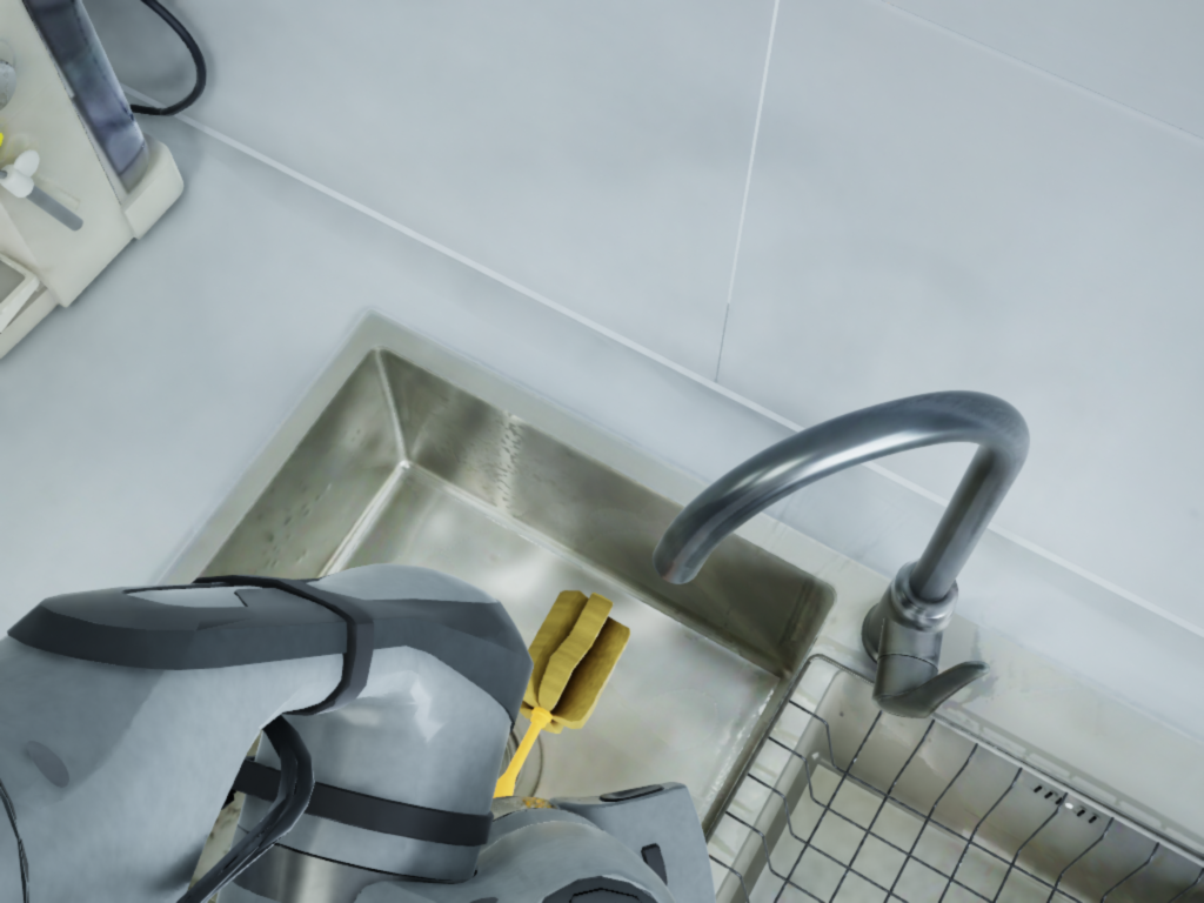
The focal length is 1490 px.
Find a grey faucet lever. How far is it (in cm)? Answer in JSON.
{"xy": [891, 691], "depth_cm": 88.9}
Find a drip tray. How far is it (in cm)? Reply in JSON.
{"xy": [17, 301], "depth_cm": 103.6}
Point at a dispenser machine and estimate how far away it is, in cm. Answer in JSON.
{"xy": [92, 108], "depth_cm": 99.5}
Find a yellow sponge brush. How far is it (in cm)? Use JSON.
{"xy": [575, 671], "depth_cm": 91.7}
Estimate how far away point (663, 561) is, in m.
0.697
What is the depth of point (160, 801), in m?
0.389
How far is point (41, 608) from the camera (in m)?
0.419
